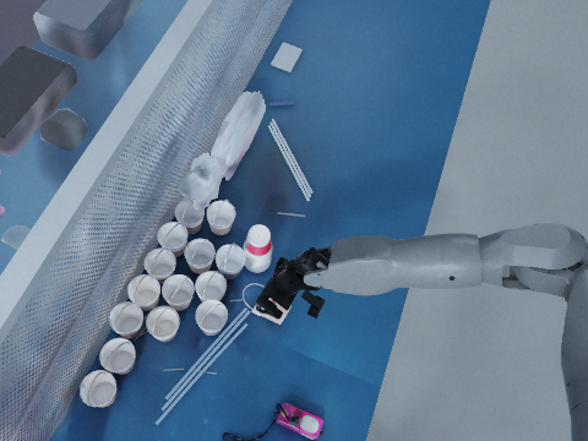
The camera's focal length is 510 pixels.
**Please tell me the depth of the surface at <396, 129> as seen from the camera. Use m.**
1.62 m

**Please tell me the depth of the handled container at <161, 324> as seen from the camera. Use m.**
1.22 m

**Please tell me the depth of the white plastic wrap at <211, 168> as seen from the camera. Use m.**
1.30 m

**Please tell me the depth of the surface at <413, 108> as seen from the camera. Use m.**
1.67 m

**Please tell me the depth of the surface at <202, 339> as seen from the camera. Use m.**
1.22 m

